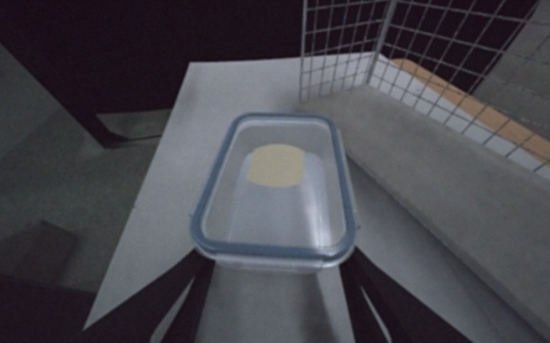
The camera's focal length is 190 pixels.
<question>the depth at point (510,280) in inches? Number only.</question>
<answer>5.2</answer>
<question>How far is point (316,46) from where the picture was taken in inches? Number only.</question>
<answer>40.6</answer>
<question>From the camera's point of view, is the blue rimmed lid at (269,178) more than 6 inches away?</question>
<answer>no</answer>
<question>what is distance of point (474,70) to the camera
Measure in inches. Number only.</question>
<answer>33.3</answer>
